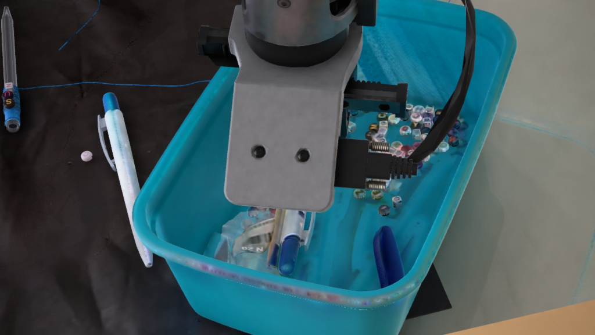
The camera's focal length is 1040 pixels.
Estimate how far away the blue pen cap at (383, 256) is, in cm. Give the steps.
Real size ≈ 1.4 cm
Opposite edges: (374, 258), (399, 253)
Size in the image = √((399 − 374)² + (258 − 253)²) = 25 px
Depth = focal length × real size ÷ size in the image = 1040 × 1.4 ÷ 25 = 58.2 cm
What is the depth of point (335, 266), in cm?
55.0
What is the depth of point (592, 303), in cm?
35.3
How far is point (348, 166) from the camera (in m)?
0.473
